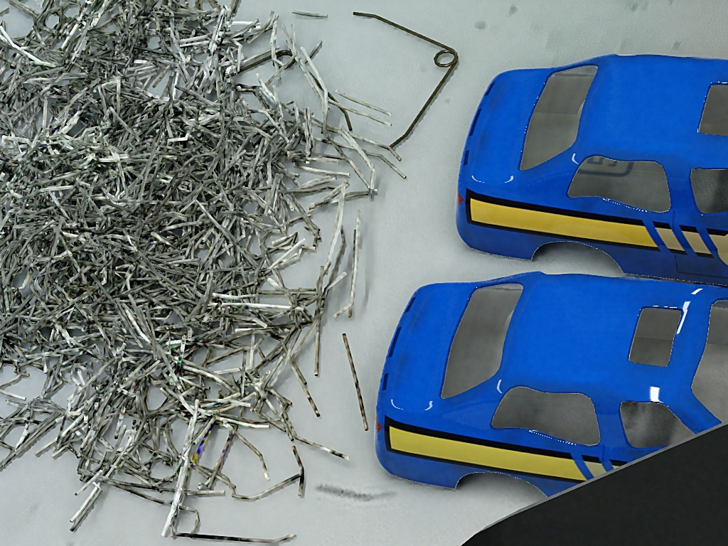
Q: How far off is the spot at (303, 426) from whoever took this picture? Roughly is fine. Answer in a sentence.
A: The camera is separated from the spot at (303, 426) by 67 cm.
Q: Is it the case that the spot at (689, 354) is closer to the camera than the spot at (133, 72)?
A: yes
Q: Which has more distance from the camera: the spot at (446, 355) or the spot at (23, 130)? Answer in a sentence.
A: Comparing the spot at (23, 130) with the spot at (446, 355), the object at greater depth is the spot at (23, 130).
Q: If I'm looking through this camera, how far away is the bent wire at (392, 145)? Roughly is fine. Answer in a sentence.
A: The bent wire at (392, 145) appears at a camera distance of 72 cm.
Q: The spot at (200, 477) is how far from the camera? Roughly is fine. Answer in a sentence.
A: The spot at (200, 477) lies at roughly 67 cm from the camera.
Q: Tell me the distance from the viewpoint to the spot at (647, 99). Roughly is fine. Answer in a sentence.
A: Measured from the camera, the spot at (647, 99) is 67 cm away.
